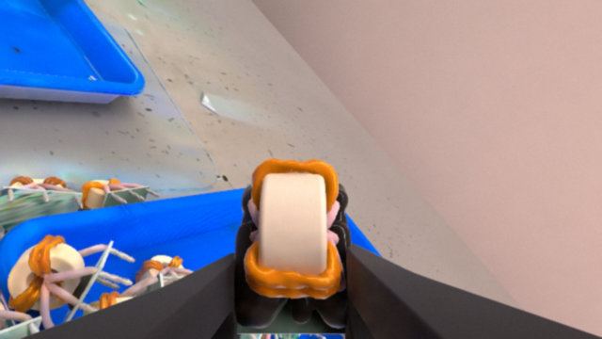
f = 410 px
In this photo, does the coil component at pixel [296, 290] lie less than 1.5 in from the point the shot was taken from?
no
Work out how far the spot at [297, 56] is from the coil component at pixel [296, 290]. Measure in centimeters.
roughly 97.9 cm
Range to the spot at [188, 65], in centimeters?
roughly 52.8 cm
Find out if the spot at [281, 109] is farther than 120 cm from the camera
no
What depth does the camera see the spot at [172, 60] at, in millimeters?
roughly 506 mm
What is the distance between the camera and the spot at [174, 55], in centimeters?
roughly 52.1 cm
